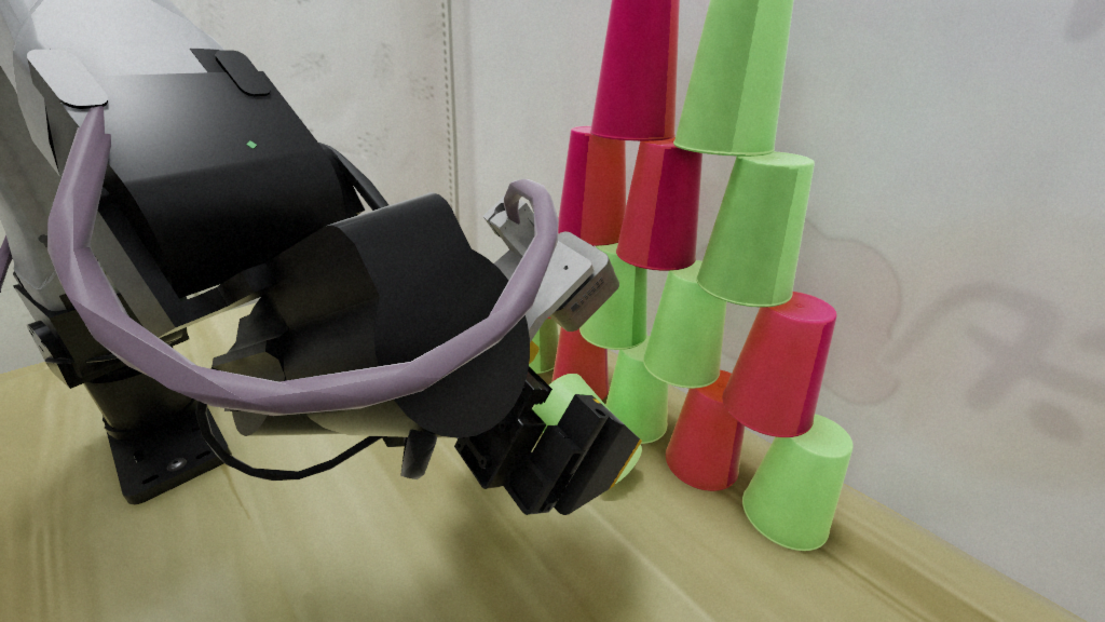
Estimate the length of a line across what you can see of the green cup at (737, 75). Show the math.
True size ~ 5.0 cm
Edges: (692, 69), (783, 81)
Apparent size = sqrt((783 - 692)**2 + (81 - 69)**2) = 92 px
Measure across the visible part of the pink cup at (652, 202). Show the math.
True size ~ 5.0 cm
Edges: (627, 201), (699, 206)
Apparent size = sqrt((699 - 627)**2 + (206 - 201)**2) = 72 px
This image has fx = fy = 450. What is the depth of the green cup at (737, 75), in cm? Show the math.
Distance = focal length * true size / apparent size = 450 * 5.0 / 92 = 24.5 cm
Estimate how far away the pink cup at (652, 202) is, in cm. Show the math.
Distance = focal length * true size / apparent size = 450 * 5.0 / 72 = 31.2 cm
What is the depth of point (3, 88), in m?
0.251
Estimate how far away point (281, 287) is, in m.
0.143
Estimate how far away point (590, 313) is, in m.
0.245
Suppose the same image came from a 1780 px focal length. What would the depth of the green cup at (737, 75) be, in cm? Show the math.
Distance = focal length * true size / apparent size = 1780 * 5.0 / 92 = 96.7 cm
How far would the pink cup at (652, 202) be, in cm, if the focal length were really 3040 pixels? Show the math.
Distance = focal length * true size / apparent size = 3040 * 5.0 / 72 = 211.1 cm
